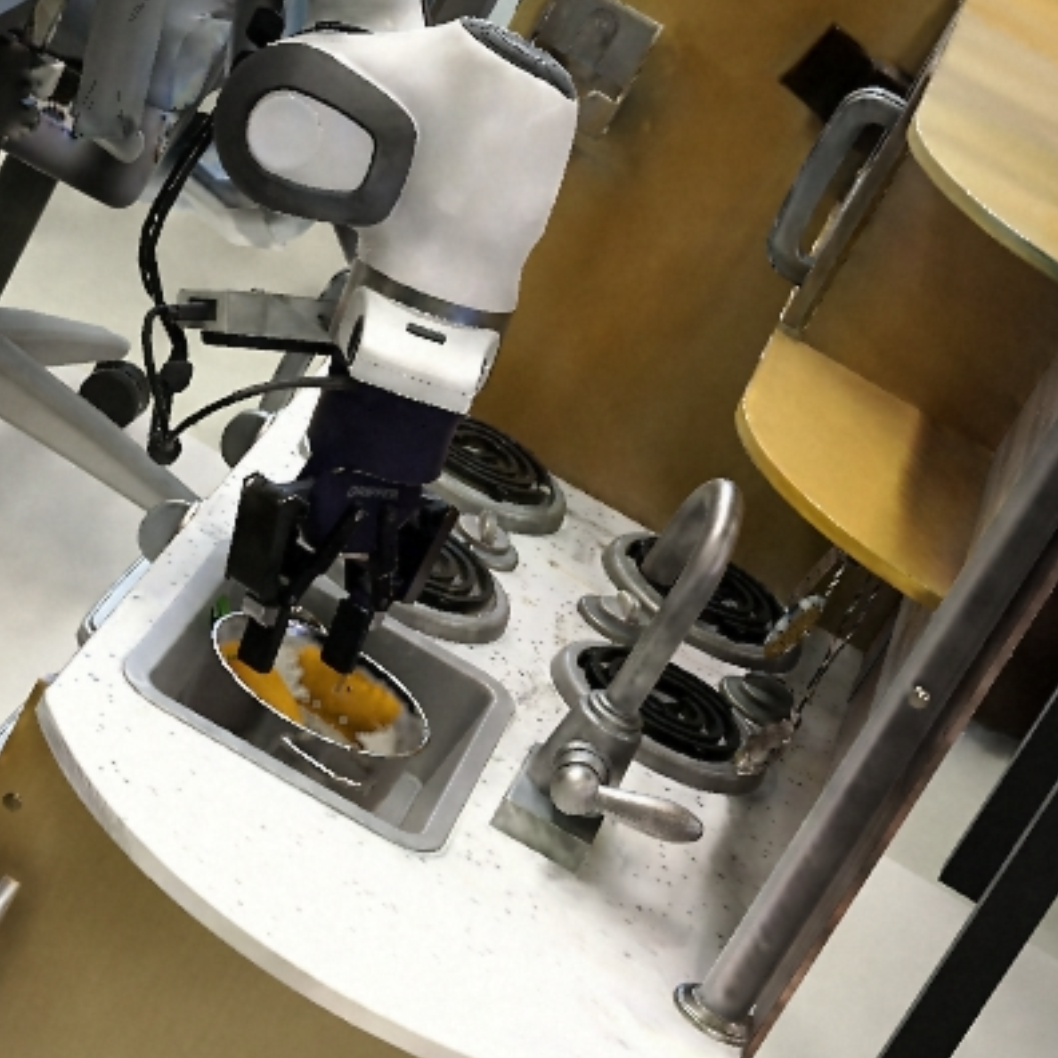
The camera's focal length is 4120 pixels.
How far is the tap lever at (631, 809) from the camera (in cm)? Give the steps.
Real size ≈ 8.2 cm
Edge pixels: (550, 769), (694, 841)
Size in pixels = √((694 − 550)² + (841 − 769)²) = 161 px
Distance = focal length × real size ÷ size in pixels = 4120 × 8.2 ÷ 161 = 209.8 cm
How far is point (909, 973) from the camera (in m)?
3.648
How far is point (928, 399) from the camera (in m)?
2.208
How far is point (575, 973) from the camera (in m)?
2.018
